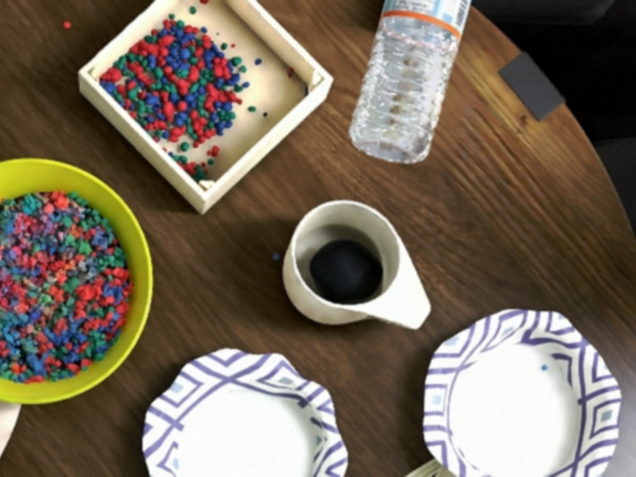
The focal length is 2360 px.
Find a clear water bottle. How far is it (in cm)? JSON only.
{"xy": [380, 122], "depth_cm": 173.8}
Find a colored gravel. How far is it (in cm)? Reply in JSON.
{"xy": [56, 252], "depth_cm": 173.3}
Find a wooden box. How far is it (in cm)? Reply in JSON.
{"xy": [272, 82], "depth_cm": 179.0}
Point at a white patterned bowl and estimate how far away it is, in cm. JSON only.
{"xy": [497, 371], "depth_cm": 177.5}
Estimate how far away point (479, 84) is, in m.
1.815
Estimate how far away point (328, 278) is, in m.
1.726
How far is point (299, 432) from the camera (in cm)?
175.2
